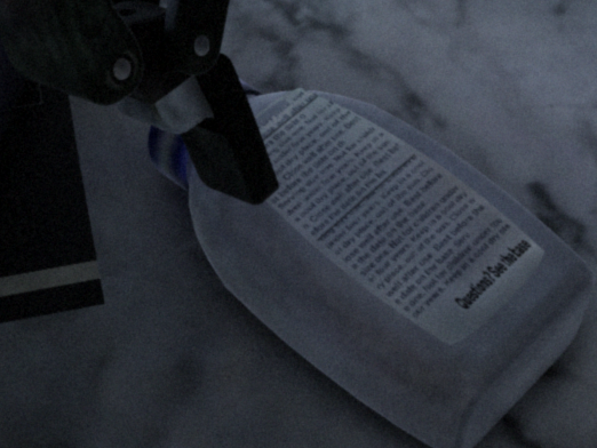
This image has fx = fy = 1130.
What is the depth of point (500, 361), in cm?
29.2
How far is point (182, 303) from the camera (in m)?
0.345
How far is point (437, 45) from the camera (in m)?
0.405
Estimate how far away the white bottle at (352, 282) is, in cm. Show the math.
Physical size ≈ 7.3 cm
Opposite edges: (297, 352), (456, 154)
Size in the image = √((456 - 297)² + (352 - 154)²) = 254 px
Distance = focal length · physical size / size in the image = 1130 · 7.3 / 254 = 32.5 cm
